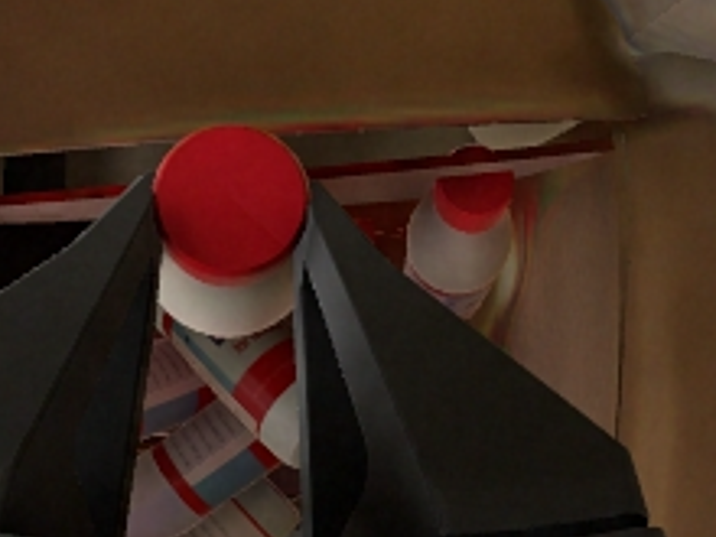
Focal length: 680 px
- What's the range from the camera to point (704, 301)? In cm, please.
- Approximately 14.7 centimetres.
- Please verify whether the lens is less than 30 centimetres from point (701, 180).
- Yes
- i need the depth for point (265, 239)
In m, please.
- About 0.101 metres from the camera.
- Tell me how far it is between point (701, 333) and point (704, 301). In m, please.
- Roughly 0.007 metres.
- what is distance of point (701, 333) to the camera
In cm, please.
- Looks like 14.8 centimetres.
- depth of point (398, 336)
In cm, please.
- About 6.9 centimetres.
